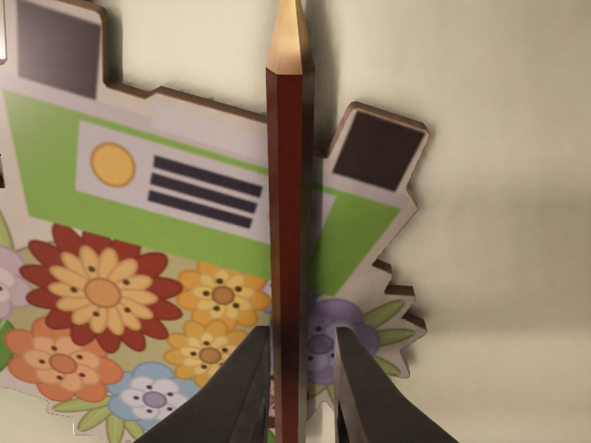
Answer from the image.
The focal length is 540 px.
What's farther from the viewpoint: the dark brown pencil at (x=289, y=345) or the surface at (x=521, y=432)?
the surface at (x=521, y=432)
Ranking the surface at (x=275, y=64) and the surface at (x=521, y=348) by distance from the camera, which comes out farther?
the surface at (x=521, y=348)
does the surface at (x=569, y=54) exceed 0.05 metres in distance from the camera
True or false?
true
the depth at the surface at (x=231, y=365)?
roughly 0.089 metres
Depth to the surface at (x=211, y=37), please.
roughly 0.087 metres
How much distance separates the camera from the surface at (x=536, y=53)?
roughly 0.088 metres
